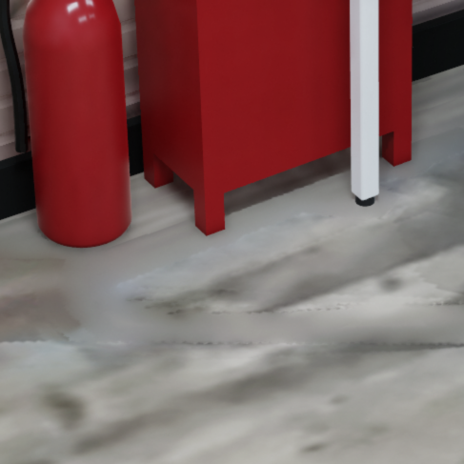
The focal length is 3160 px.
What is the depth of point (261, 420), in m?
4.016
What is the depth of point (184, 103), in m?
4.266
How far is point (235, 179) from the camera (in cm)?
432.5
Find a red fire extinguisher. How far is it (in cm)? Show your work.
Location: (79, 213)
Edges: (29, 125), (126, 120)
Span in the image = √((126 - 29)² + (125 - 120)²) = 97 px
Physical span ≈ 13.1 cm
Depth = focal length · physical span / span in the image = 3160 · 13.1 / 97 = 426.8 cm
